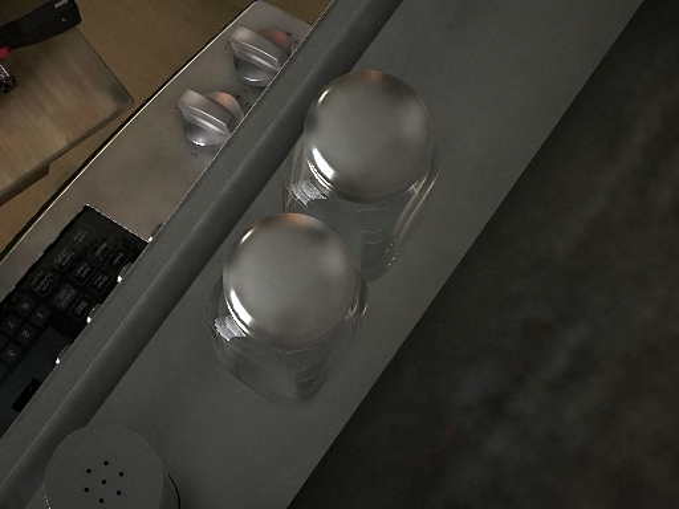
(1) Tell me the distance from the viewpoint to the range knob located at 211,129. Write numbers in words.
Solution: one thousand three hundred fifty-three millimetres
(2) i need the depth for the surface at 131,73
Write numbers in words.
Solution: two thousand three hundred forty-four millimetres
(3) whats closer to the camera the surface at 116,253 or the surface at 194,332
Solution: the surface at 194,332
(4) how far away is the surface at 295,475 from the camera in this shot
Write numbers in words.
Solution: five hundred twenty-three millimetres
